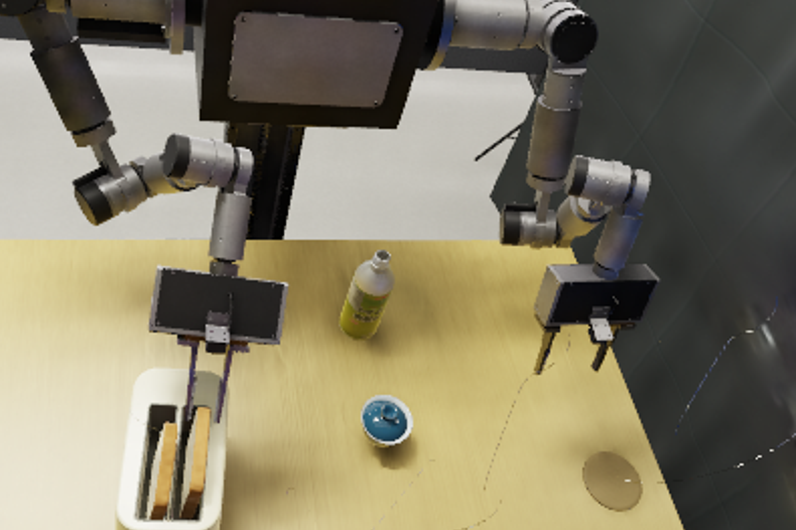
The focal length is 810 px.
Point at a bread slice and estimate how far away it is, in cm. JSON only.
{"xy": [198, 468], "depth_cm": 98.1}
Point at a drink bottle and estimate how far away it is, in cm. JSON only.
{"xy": [355, 319], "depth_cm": 133.7}
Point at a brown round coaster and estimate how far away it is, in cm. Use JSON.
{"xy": [619, 488], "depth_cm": 131.8}
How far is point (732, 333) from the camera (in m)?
1.760
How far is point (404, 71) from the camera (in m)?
1.115
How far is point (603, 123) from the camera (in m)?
2.147
